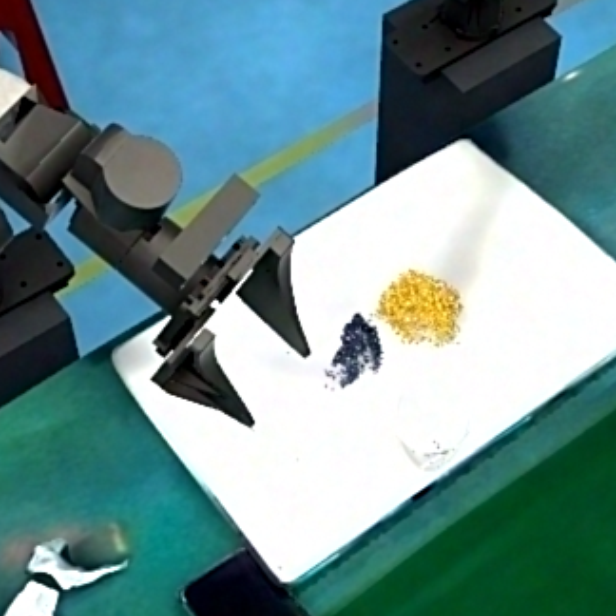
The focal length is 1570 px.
Okay, how far behind the black phone at column 225, row 596 does the point at column 86, row 308 sit, in centimetres? Digits only. 108
Okay, how far behind the point at column 521, row 417 does the point at column 462, row 50 sit, in centimetres? Digits only. 26
Find the distance between the point at column 179, row 80 and the camera. (in centimetres) Digits only. 266
Distance from camera to the point at column 442, row 596: does it exceed 60 centimetres? (yes/no) yes
Estimate how far from the lens the point at column 535, row 535 is. (in centimetres) Digits only. 137
